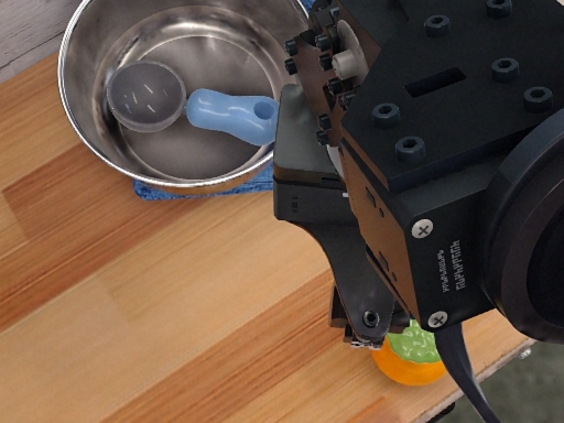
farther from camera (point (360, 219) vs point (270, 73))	point (270, 73)
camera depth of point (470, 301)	18cm
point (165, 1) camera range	48cm
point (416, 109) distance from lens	18cm
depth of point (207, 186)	44cm
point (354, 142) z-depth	18cm
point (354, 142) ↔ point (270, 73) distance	31cm
